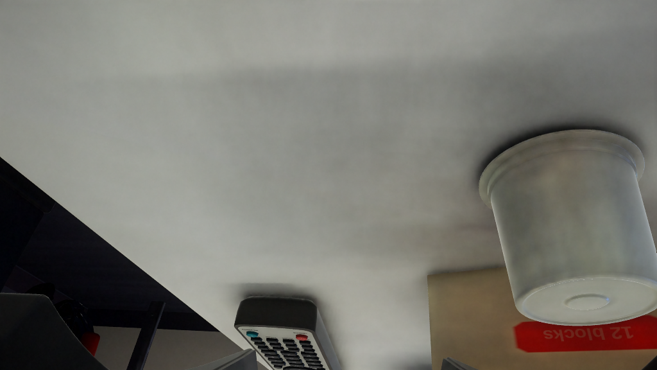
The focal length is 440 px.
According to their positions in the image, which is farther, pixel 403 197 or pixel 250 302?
pixel 250 302

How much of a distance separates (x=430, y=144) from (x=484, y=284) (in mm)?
96

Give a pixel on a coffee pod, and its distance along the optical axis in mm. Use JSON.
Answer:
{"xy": [564, 197], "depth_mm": 120}

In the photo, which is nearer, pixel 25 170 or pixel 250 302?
pixel 25 170

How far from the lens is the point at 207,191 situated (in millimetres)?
178

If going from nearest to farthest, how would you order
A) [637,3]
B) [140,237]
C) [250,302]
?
[637,3] < [140,237] < [250,302]

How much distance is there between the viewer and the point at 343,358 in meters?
0.371

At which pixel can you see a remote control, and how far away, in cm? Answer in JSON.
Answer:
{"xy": [285, 327], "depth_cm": 25.1}

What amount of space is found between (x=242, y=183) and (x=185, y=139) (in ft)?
0.096

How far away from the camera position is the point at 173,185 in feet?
0.582

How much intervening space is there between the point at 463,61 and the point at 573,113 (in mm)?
39

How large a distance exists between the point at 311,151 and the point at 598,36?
88 mm

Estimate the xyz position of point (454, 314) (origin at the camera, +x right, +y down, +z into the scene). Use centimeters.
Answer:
(5.9, 6.0, 20.4)

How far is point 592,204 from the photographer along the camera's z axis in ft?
0.382

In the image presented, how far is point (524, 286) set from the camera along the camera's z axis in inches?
4.69

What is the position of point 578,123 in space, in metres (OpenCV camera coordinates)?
(0.074, -0.018, 0.129)

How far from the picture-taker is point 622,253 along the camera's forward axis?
0.108 metres

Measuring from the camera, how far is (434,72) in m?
0.119

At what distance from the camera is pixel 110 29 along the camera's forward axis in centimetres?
11.8
